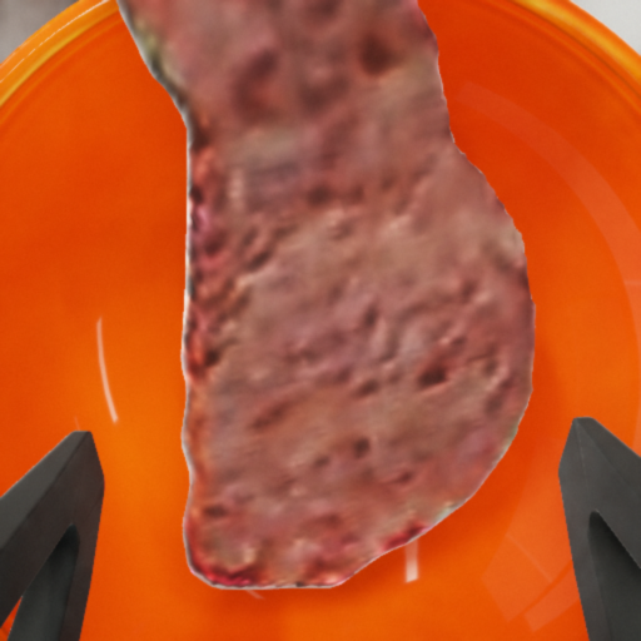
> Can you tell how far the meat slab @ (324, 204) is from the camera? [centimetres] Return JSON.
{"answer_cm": 12.0}
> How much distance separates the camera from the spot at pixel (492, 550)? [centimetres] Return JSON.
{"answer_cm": 16.6}
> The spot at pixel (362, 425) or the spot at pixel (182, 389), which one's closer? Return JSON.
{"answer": "spot at pixel (362, 425)"}
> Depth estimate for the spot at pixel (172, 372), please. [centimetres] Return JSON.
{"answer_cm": 17.3}
